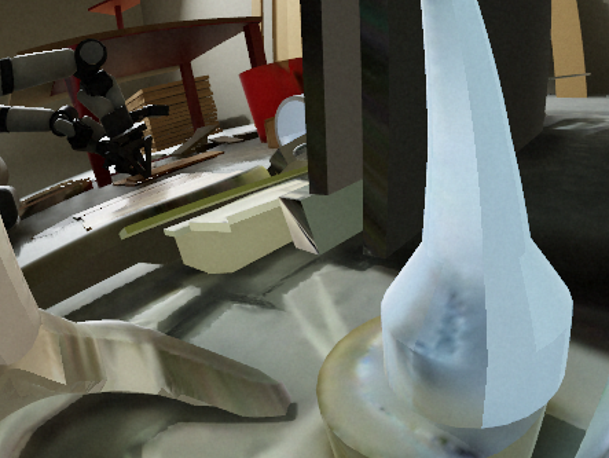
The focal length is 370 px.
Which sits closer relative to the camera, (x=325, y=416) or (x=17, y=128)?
(x=325, y=416)

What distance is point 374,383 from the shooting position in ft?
0.234

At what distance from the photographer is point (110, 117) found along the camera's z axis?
1.955 ft

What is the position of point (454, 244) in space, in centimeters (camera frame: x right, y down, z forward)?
(2.3, 0.2, 5.4)

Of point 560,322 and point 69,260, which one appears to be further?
point 69,260

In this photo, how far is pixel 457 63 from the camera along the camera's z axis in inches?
1.84

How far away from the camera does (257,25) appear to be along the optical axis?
129.6 cm

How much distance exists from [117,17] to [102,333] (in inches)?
52.90

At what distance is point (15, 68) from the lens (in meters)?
0.447

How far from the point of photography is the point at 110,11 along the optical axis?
1.069m

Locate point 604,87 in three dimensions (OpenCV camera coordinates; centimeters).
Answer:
(106.2, -52.3, 96.3)

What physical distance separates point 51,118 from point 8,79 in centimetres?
27.0

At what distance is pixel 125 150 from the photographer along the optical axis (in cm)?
60.8

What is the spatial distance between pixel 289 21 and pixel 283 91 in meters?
1.154

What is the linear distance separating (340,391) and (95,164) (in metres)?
1.081

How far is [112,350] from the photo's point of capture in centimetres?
11.8

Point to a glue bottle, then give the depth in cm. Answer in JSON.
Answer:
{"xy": [450, 341], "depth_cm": 5.2}

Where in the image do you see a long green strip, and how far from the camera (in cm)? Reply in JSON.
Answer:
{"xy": [242, 189], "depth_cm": 24.8}

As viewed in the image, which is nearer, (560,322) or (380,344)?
(560,322)
